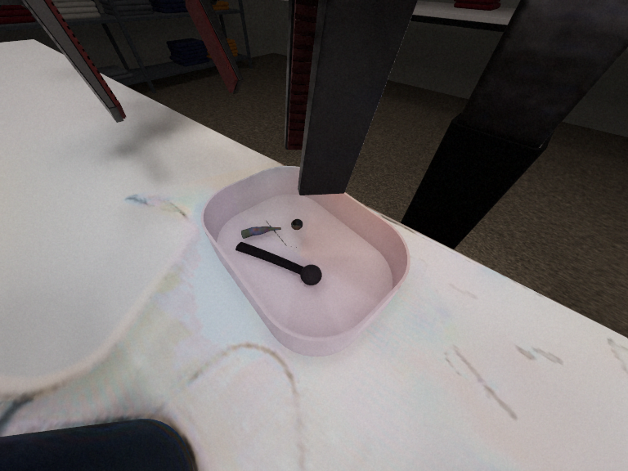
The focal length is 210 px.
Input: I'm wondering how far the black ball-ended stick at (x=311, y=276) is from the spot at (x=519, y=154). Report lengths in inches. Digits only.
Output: 18.3
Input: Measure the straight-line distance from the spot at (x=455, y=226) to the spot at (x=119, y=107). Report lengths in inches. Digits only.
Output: 24.4
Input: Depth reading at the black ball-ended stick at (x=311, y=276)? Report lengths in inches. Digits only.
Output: 5.3
